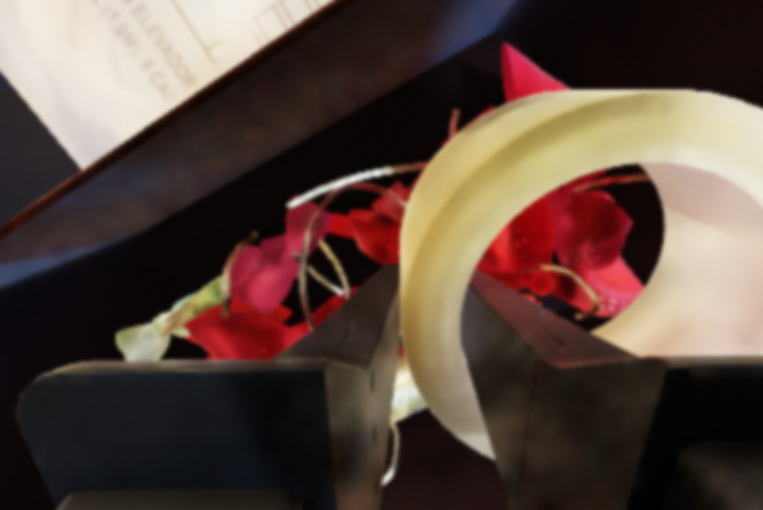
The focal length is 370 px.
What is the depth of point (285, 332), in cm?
17.5
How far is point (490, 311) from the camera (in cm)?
7.4
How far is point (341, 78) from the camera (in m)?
0.12
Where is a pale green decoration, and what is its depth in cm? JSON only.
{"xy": [145, 338], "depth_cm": 18.2}
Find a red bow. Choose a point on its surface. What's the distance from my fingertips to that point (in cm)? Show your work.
Where the fingertips would meet: pixel (421, 282), depth ≈ 10.8 cm
Red bow: pixel (603, 220), depth ≈ 16.4 cm
Forward = object depth - fingertip depth = 16.4 - 10.8 = 5.6 cm
Right of the fingertips ≈ 8.5 cm
Down from the fingertips ≈ -1.7 cm
Straight-line distance = sqrt(forward^2 + right^2 + down^2) = sqrt(5.6^2 + 8.5^2 + (-1.7)^2) = 10.3 cm
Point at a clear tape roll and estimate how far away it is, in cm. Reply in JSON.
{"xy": [761, 234], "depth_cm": 8.7}
